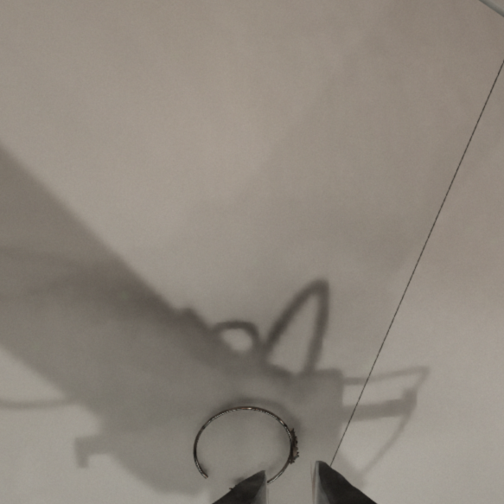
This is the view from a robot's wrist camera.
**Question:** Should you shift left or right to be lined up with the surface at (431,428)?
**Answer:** Right

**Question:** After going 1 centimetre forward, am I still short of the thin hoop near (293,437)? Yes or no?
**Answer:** Yes

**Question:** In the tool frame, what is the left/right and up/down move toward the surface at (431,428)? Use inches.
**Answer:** Right 3.5 inches and down 0.6 inches

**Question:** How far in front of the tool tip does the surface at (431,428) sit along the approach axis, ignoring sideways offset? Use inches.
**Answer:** About 2.2 inches

